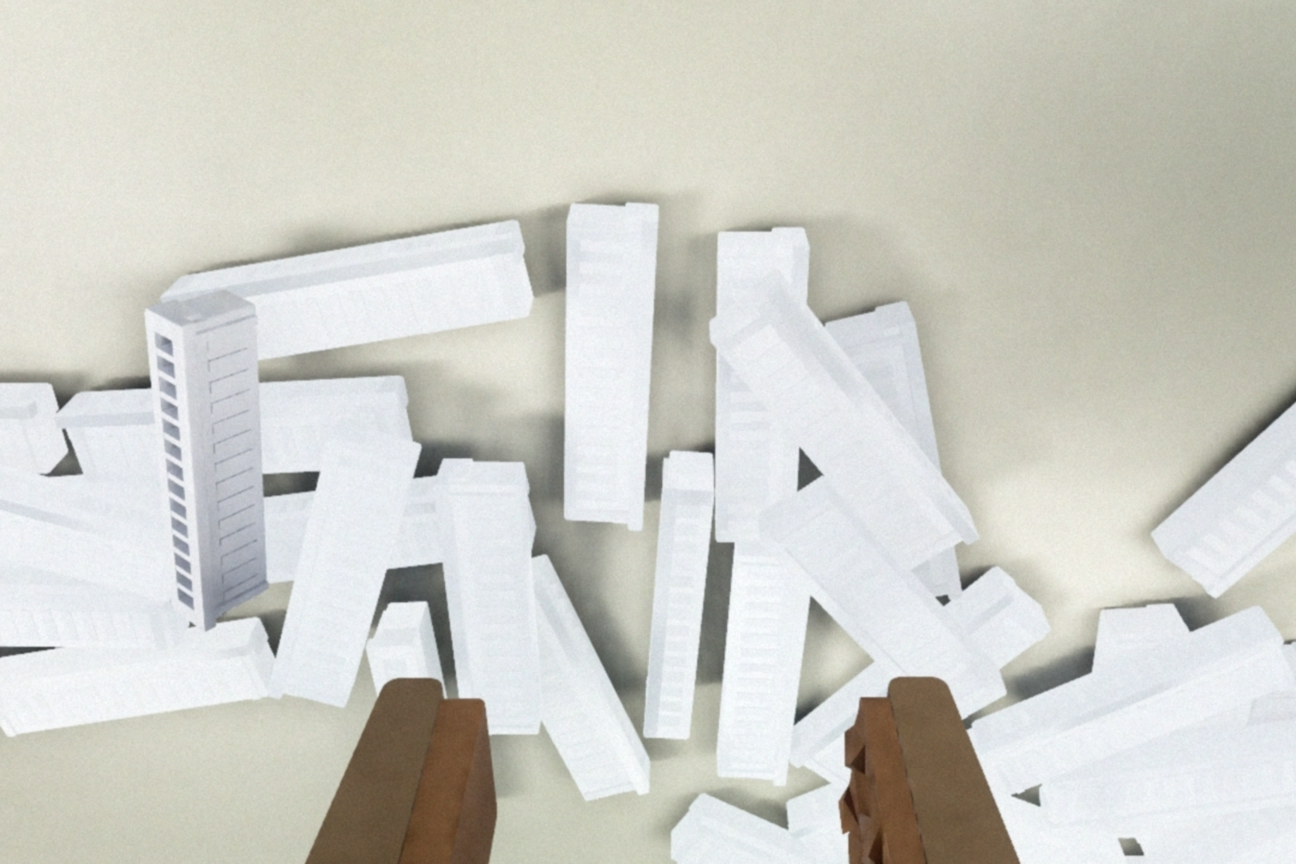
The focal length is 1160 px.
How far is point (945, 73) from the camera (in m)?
0.094
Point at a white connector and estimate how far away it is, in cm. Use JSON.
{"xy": [195, 431], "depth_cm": 9.6}
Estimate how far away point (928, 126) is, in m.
0.096
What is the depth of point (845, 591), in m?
0.109
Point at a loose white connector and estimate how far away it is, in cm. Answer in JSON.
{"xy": [1252, 647], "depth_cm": 11.1}
